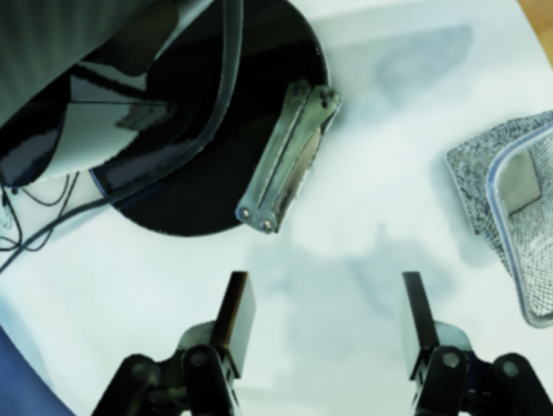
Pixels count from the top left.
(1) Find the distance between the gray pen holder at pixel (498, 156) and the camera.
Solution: 10.2 cm
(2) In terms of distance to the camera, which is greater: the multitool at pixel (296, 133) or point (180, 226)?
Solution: point (180, 226)
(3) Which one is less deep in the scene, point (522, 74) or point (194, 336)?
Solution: point (194, 336)
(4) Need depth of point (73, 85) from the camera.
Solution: 7.7 cm
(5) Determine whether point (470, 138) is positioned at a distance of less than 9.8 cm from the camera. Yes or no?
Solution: no
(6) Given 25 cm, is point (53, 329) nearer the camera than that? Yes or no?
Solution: no
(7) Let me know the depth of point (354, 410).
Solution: 28.2 cm
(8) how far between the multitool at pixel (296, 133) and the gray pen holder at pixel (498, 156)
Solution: 11.5 cm
